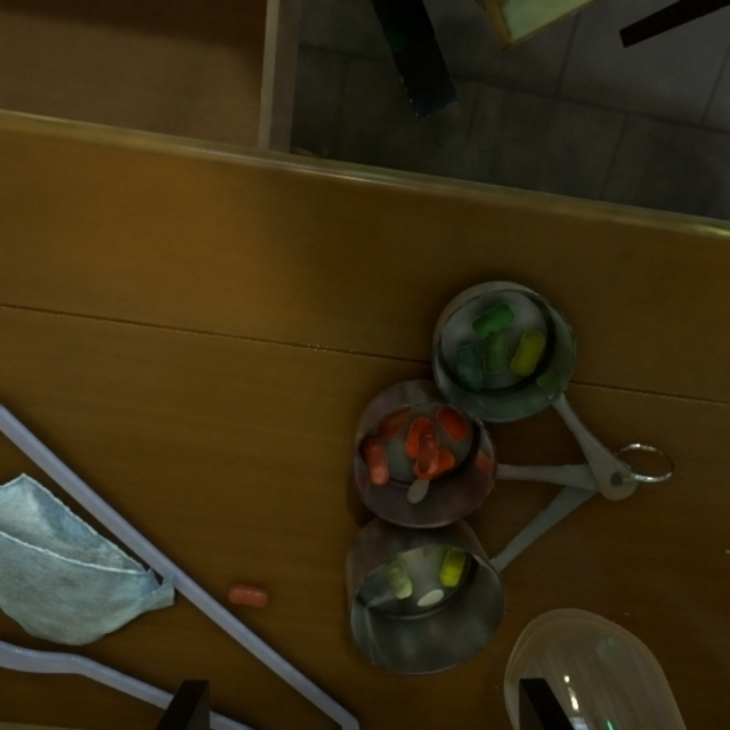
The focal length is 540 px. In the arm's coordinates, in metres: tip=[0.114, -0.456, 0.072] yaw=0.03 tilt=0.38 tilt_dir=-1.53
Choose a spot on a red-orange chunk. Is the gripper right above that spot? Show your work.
Red-orange chunk: at (445, 416)
Going straight down, the gripper lands at: (363, 447)
Offset right in the image ~ 0.042 m
Offset up in the image ~ 0.023 m
Image right, in the arm's axes = (cos(yaw), sin(yaw)) = (cos(0.03), sin(0.03)) = (1.000, 0.030)
Image up, in the arm's axes = (-sin(yaw), cos(yaw)) = (-0.030, 1.000)
Move = offset right * image right + offset up * image up = 0.042 * (1.000, 0.030) + 0.023 * (-0.030, 1.000) = (0.041, 0.024) m
Target = tip + move = (0.114, -0.456) + (0.041, 0.024) = (0.155, -0.432) m
Distance to move = sqrt(0.041**2 + 0.024**2) = 0.048 m
Lined up (within 0.02 m)? 0.048 >= 0.02, so no
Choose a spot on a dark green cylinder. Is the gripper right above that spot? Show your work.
Dark green cylinder: at (473, 378)
Going straight down, the gripper lands at: (363, 447)
Offset right in the image ~ 0.054 m
Offset up in the image ~ 0.045 m
Image right, in the arm's axes = (cos(yaw), sin(yaw)) = (cos(0.03), sin(0.03)) = (1.000, 0.030)
Image up, in the arm's axes = (-sin(yaw), cos(yaw)) = (-0.030, 1.000)
Move = offset right * image right + offset up * image up = 0.054 * (1.000, 0.030) + 0.045 * (-0.030, 1.000) = (0.053, 0.047) m
Target = tip + move = (0.114, -0.456) + (0.053, 0.047) = (0.167, -0.409) m
Distance to move = sqrt(0.053**2 + 0.047**2) = 0.071 m
Lined up (within 0.02 m)? 0.071 >= 0.02, so no
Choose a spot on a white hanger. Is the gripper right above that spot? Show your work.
White hanger: at (305, 689)
Going straight down, the gripper lands at: (363, 447)
Offset right in the image ~ -0.038 m
Offset up in the image ~ -0.178 m
Image right, in the arm's axes = (cos(yaw), sin(yaw)) = (cos(0.03), sin(0.03)) = (1.000, 0.030)
Image up, in the arm's axes = (-sin(yaw), cos(yaw)) = (-0.030, 1.000)
Move = offset right * image right + offset up * image up = -0.038 * (1.000, 0.030) + (-0.178) * (-0.030, 1.000) = (-0.033, -0.179) m
Target = tip + move = (0.114, -0.456) + (-0.033, -0.179) = (0.081, -0.635) m
Distance to move = sqrt((-0.033)**2 + (-0.179)**2) = 0.182 m
Lined up (within 0.02 m)? 0.182 >= 0.02, so no
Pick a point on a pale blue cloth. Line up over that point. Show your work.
Pale blue cloth: at (70, 581)
Going straight down, the gripper lands at: (363, 447)
Offset right in the image ~ -0.162 m
Offset up in the image ~ -0.072 m
Image right, in the arm's axes = (cos(yaw), sin(yaw)) = (cos(0.03), sin(0.03)) = (1.000, 0.030)
Image up, in the arm's axes = (-sin(yaw), cos(yaw)) = (-0.030, 1.000)
Move = offset right * image right + offset up * image up = -0.162 * (1.000, 0.030) + (-0.072) * (-0.030, 1.000) = (-0.160, -0.077) m
Target = tip + move = (0.114, -0.456) + (-0.160, -0.077) = (-0.046, -0.533) m
Distance to move = sqrt((-0.160)**2 + (-0.077)**2) = 0.178 m
Lined up before the move (within 0.02 m)? 0.178 >= 0.02, so no
